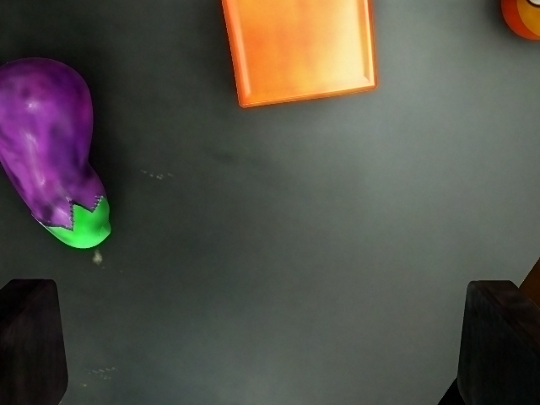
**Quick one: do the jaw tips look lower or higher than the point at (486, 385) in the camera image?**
Higher

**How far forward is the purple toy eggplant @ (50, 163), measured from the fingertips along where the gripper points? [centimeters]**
~10.2 centimeters

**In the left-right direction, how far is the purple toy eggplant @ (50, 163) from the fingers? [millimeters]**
Left 80 millimeters

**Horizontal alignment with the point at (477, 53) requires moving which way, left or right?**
Right

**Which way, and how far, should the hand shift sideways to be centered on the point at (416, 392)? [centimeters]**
Right 7.4 centimeters

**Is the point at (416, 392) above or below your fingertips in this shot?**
Below

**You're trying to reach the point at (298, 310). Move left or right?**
Right

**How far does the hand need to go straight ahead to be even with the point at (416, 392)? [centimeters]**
~13.5 centimeters

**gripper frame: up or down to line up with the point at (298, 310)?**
Down

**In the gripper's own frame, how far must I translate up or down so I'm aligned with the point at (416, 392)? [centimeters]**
Down 11.6 centimeters

